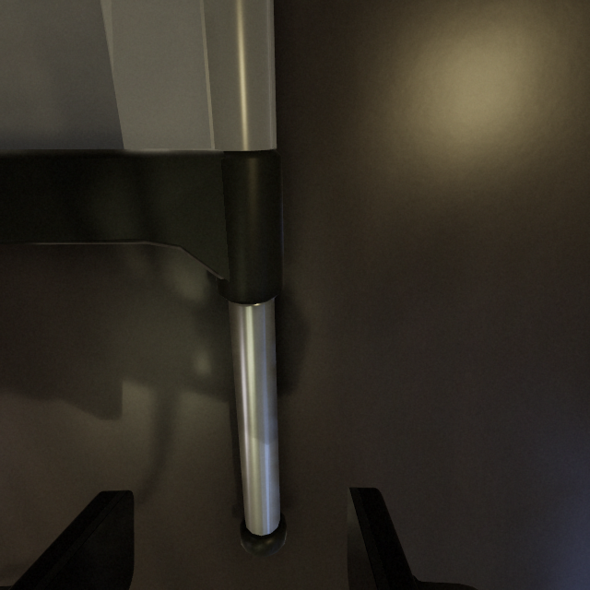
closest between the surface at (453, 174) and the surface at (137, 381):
the surface at (453, 174)
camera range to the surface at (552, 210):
12.0 cm
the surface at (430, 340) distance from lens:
13.7 cm
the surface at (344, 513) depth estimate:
17.0 cm
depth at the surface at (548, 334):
13.6 cm
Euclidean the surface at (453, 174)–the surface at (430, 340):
5.4 cm
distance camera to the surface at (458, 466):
16.0 cm
